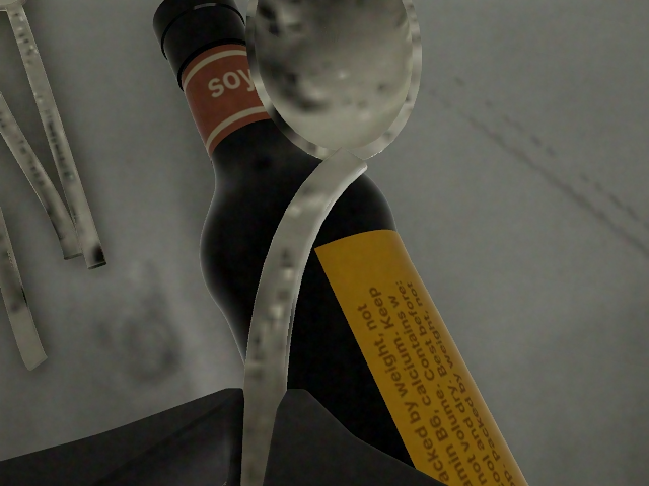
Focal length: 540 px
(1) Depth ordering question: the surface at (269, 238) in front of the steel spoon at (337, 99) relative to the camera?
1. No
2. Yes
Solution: 1
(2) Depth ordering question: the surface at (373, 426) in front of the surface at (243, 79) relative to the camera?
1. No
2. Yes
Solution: 2
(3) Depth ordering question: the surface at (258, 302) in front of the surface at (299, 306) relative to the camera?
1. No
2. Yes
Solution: 2
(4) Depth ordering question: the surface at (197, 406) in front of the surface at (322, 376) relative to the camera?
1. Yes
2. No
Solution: 1
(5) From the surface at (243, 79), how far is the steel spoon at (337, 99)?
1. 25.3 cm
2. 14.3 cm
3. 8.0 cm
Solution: 3
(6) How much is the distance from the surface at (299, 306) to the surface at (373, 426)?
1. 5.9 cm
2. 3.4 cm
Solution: 2
